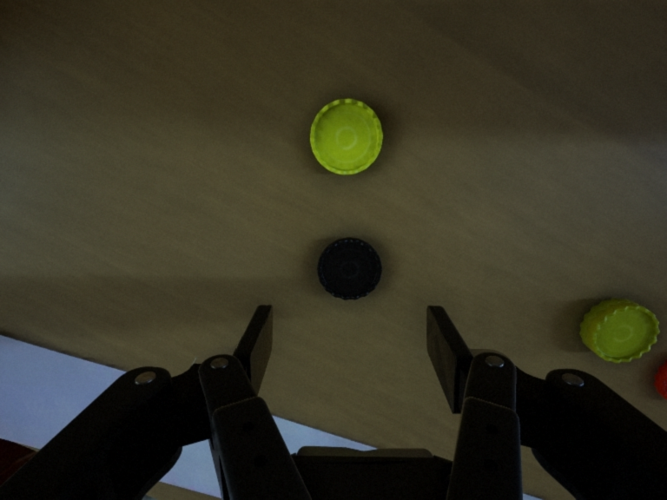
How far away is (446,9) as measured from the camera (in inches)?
5.48

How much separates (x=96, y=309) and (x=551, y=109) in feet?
0.802

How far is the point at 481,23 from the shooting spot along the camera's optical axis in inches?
5.52

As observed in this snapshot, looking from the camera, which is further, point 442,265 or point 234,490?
point 442,265

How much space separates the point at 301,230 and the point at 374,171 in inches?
1.78

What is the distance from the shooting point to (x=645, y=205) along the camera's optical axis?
0.161 metres

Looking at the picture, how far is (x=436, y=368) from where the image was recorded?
0.131 meters

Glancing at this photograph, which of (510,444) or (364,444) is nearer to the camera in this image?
(510,444)

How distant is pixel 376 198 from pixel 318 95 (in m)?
0.053

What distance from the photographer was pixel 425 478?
2.68 inches

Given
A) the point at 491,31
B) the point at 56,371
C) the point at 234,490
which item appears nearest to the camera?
the point at 234,490

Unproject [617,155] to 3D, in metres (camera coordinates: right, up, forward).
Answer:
(0.130, 0.043, 0.154)

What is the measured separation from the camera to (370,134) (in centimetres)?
15.0

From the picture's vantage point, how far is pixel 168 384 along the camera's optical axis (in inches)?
3.58

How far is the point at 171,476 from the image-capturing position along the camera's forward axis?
0.213 meters

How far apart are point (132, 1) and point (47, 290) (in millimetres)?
147

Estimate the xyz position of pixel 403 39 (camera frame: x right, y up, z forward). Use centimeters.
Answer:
(2.9, 8.9, 14.3)

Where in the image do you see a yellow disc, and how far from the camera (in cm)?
[339,150], 15.2 cm
